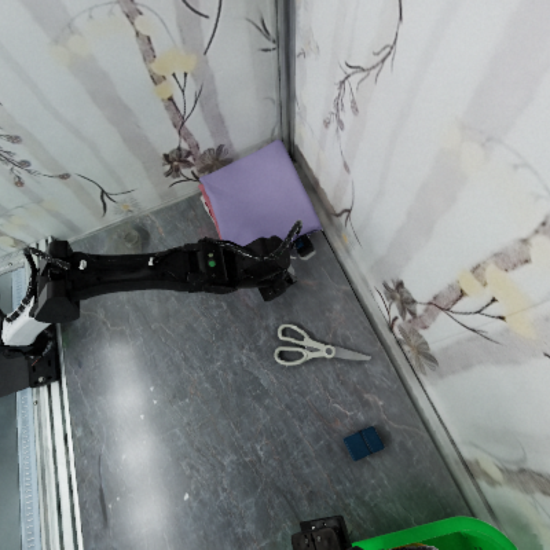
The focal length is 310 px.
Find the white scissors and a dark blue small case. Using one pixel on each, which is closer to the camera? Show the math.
White scissors: pixel (316, 347), depth ≈ 66.2 cm
Dark blue small case: pixel (366, 440), depth ≈ 57.9 cm
Comparison: 57.9 < 66.2
Closer: dark blue small case
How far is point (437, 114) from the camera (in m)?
0.359
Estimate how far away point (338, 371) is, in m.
0.649
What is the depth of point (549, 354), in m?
0.336
